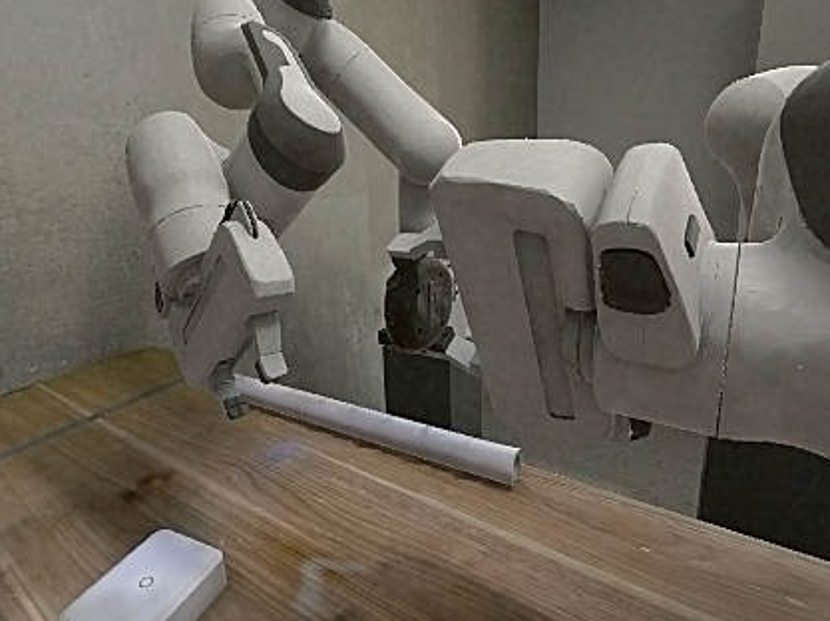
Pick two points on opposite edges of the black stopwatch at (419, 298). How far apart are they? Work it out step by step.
True size ≈ 5.6 cm
Edge pixels: (419, 264), (419, 351)
Apparent size = 351 - 264 = 87 px
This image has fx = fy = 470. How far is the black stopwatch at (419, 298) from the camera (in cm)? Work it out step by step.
Distance from the camera = focal length · true size / apparent size = 470 · 5.6 / 87 = 30.3 cm
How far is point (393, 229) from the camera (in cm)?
168.6
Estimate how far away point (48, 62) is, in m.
0.812
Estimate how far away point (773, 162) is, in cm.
20.7
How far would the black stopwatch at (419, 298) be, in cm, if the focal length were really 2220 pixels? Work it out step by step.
Distance from the camera = focal length · true size / apparent size = 2220 · 5.6 / 87 = 142.9 cm
